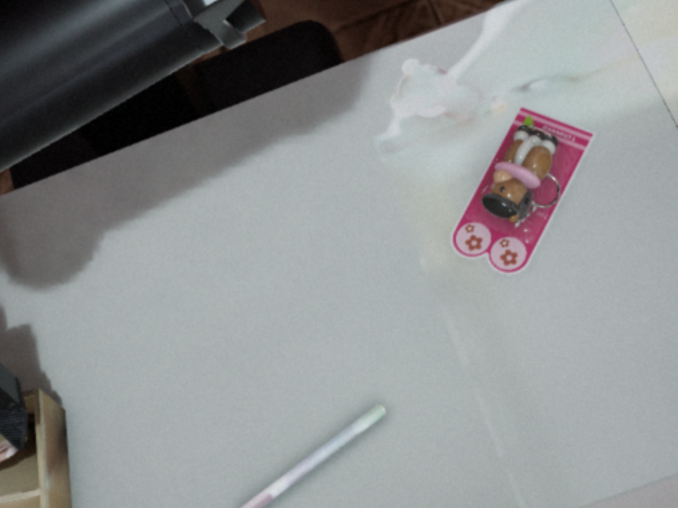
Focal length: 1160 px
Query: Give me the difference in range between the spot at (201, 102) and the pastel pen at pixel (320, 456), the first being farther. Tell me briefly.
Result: Roughly 81.3 centimeters.
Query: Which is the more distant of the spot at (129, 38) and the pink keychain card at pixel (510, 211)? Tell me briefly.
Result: The pink keychain card at pixel (510, 211) is deeper.
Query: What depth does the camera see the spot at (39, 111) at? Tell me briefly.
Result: It's 55.2 centimeters away.
